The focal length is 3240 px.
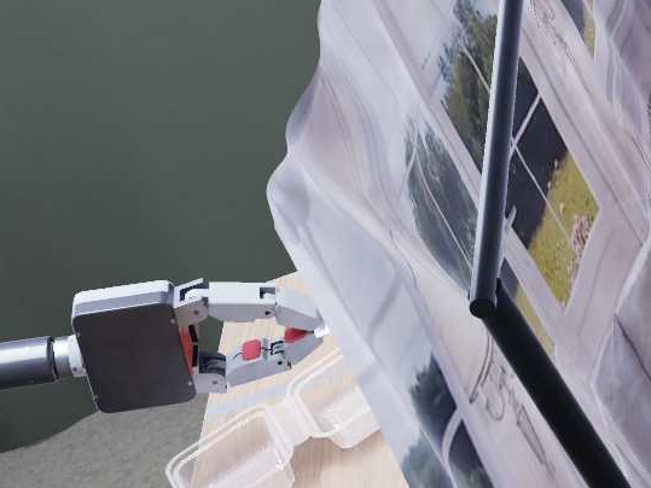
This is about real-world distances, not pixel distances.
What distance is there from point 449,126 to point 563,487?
13.62 inches

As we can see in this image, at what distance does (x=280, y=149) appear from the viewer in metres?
5.148

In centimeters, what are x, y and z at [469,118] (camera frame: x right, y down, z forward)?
(11.9, -10.4, 269.1)

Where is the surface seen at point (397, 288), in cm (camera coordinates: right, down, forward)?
(5.1, 3.1, 228.1)

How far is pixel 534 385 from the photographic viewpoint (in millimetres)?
2199

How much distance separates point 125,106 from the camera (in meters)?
5.133

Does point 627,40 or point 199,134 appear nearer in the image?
point 627,40

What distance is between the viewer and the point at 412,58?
262.5 centimetres

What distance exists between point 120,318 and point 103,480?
190.0 centimetres

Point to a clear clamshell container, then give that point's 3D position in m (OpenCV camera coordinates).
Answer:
(238, 475), at (-0.097, 0.257, 3.603)

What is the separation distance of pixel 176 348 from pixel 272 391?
0.204 meters

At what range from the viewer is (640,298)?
9.489 feet

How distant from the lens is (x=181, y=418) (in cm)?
539.4

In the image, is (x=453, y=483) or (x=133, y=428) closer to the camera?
(x=453, y=483)

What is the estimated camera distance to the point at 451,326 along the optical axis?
235.3 centimetres

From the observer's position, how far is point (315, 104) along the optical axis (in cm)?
232.5

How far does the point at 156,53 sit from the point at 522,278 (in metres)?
2.433

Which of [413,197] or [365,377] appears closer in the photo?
[365,377]
